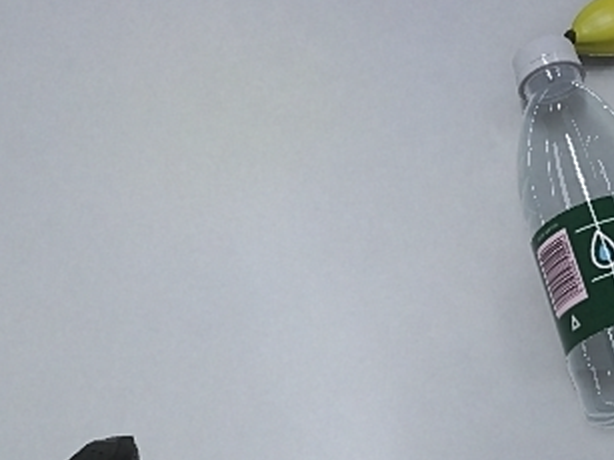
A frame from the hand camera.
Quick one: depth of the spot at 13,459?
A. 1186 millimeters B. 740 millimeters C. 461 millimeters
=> C.
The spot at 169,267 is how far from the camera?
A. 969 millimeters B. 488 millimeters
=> B.
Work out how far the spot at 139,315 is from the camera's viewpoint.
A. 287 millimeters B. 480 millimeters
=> B.
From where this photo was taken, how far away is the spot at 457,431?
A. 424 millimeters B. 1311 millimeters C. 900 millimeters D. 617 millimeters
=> A.
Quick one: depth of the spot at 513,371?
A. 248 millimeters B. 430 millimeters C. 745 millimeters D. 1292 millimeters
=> B.
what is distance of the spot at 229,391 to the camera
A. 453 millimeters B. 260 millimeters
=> A.
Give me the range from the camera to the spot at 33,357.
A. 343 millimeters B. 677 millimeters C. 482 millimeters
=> C.
